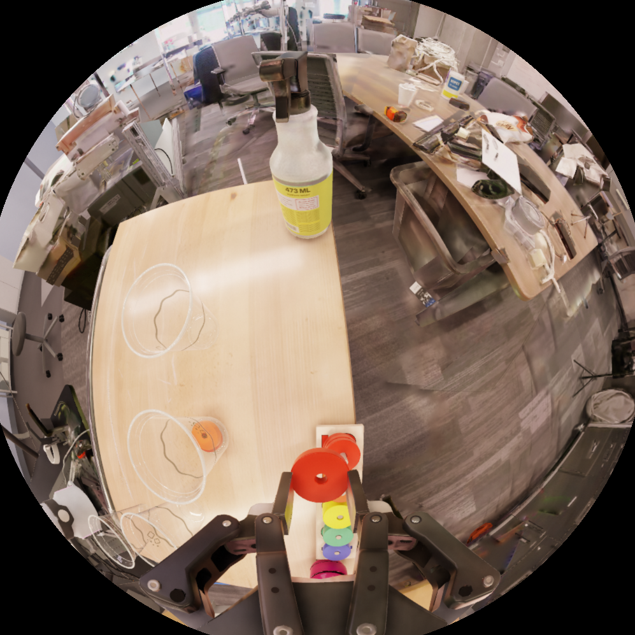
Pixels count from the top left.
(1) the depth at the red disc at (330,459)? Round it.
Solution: approximately 0.12 m
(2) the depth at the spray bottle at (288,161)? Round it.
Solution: approximately 0.18 m
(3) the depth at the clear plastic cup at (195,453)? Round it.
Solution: approximately 0.22 m
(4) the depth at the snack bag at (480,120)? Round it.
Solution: approximately 0.71 m
